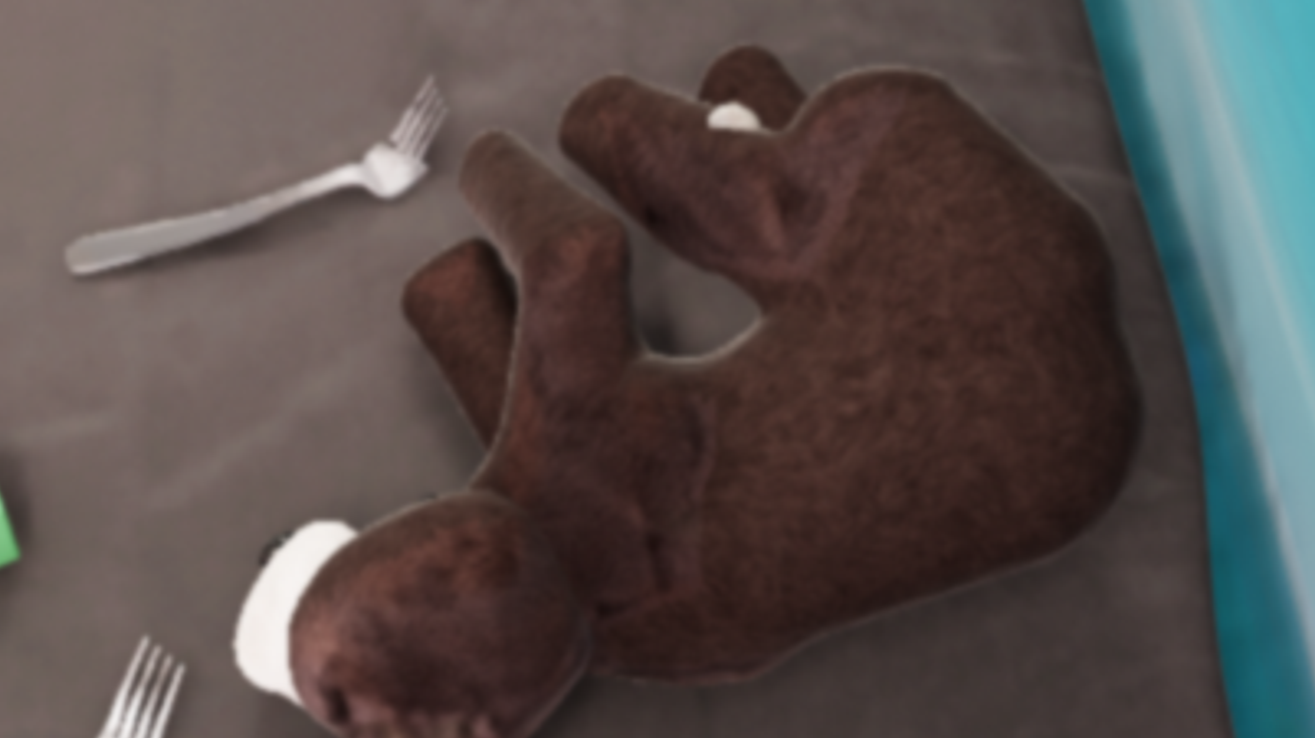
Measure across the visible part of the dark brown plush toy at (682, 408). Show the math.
Actual span ~ 28.6 cm
Edge pixels: (291, 698), (1029, 152)
Span in the image = sqrt((1029 - 291)**2 + (698 - 152)**2) = 918 px
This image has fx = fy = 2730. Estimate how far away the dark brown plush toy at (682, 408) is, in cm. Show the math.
Depth = focal length * actual span / span in the image = 2730 * 28.6 / 918 = 85.1 cm
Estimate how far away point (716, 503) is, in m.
0.84
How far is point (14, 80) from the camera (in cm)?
107.4
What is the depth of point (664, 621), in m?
0.87
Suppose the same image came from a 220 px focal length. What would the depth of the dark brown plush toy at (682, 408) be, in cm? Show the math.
Depth = focal length * actual span / span in the image = 220 * 28.6 / 918 = 6.9 cm
